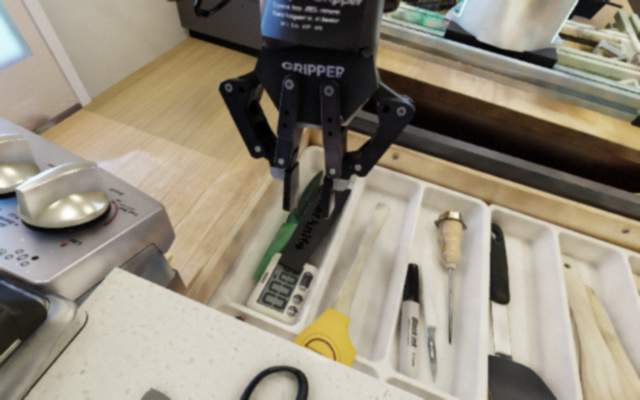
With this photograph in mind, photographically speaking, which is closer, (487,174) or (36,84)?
(487,174)

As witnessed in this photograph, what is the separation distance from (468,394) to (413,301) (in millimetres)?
103

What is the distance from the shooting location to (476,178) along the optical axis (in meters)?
0.443

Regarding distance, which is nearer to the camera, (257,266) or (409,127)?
(257,266)

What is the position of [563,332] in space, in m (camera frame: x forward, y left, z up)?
(0.355, -0.277, -0.151)

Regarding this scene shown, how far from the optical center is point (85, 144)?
151.2cm

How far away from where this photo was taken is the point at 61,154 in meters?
0.303

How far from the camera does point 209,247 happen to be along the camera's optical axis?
1.253 m

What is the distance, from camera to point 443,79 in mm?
491

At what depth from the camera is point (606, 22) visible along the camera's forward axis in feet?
2.339

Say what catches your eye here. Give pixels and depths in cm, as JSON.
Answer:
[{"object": "yellow spatula", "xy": [336, 337], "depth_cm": 30.8}, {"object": "drawer", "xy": [492, 182], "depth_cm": 43.9}, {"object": "marker pen", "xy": [412, 312], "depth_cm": 37.0}, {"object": "range knob", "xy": [49, 201], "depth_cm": 21.5}, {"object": "green knife", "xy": [278, 248], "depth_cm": 41.5}]

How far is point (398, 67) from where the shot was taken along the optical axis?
499 mm

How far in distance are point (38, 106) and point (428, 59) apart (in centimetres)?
180.9

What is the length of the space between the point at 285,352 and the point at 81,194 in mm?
188

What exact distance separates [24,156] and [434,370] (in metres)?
0.439

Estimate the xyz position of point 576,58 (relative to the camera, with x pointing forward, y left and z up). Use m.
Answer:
(0.503, -0.413, 0.228)

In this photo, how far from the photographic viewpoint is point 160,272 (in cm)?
29.9
